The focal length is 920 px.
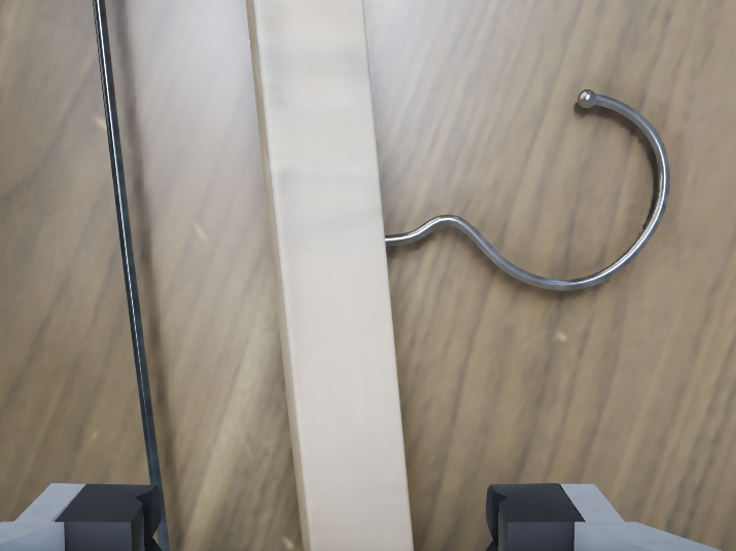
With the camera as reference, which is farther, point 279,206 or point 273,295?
point 273,295

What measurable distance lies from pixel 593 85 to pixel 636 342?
69 mm

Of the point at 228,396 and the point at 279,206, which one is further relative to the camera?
the point at 228,396

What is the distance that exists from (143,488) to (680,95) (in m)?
0.179

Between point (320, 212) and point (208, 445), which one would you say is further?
point (208, 445)

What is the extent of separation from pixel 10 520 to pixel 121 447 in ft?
0.122

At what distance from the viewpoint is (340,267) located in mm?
228

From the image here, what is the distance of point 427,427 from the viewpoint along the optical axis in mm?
249

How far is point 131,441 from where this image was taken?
0.815 feet

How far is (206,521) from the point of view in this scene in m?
0.251

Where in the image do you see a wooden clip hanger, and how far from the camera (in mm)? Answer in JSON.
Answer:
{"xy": [343, 454], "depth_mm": 232}

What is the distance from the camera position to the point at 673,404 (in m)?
0.250

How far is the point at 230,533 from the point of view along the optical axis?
0.826ft

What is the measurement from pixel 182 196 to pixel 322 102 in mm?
47

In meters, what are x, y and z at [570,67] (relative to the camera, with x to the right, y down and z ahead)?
(0.053, -0.054, 0.239)

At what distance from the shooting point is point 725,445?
0.251 m

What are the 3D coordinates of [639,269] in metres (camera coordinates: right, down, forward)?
(0.072, -0.002, 0.246)

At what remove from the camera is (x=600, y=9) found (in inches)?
9.37
